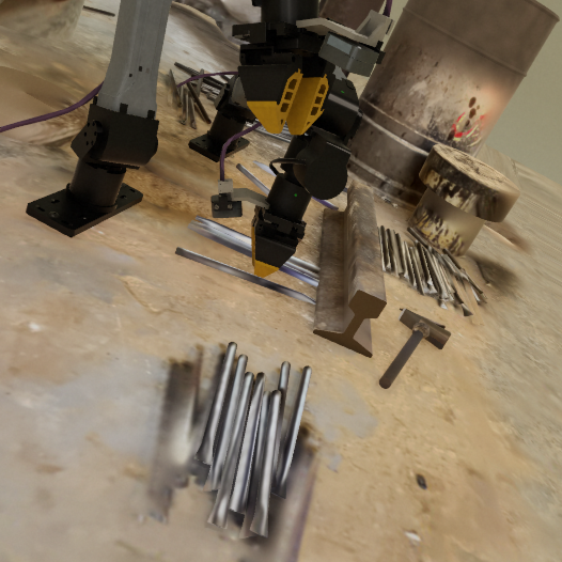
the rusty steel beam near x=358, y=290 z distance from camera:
2.9 ft
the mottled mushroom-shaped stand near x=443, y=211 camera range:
4.8 ft
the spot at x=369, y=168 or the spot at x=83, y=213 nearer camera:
the spot at x=83, y=213
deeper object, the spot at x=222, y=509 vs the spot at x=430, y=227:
the spot at x=430, y=227
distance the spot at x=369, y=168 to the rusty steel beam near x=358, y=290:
2.6 ft
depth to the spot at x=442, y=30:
4.8 ft
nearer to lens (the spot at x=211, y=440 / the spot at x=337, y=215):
the spot at x=211, y=440
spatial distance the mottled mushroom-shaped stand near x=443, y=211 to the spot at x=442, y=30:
1.3 ft
